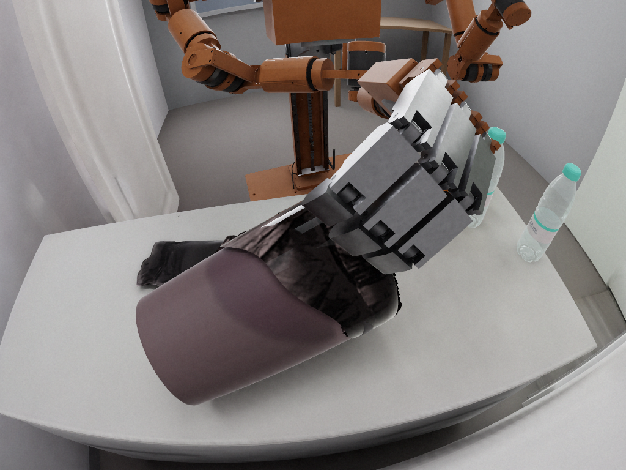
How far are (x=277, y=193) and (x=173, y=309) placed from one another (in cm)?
106.1

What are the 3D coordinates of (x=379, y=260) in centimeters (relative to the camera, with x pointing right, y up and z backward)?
(5.8, -2.2, -27.0)

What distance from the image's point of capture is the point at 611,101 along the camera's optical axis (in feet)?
3.77

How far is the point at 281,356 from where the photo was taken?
0.33m

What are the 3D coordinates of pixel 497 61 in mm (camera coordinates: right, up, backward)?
(522, 491, -704)

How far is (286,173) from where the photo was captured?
1.44 metres

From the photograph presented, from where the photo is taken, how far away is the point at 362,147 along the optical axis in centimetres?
22.1

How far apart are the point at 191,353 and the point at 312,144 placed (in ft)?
3.53

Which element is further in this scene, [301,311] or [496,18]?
[496,18]

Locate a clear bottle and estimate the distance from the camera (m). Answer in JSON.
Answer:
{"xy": [560, 206], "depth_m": 0.428}

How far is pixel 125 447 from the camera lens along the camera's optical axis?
52.4 cm

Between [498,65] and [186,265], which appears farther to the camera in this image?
[498,65]

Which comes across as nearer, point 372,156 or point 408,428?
point 372,156

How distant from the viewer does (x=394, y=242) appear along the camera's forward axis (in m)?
0.24

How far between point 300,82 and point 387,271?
16.11 inches

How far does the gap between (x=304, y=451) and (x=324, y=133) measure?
1096mm

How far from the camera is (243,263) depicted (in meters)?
0.34

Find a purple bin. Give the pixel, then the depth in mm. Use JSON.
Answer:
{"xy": [257, 322], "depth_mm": 316}

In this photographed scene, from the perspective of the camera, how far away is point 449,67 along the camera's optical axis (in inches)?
30.17
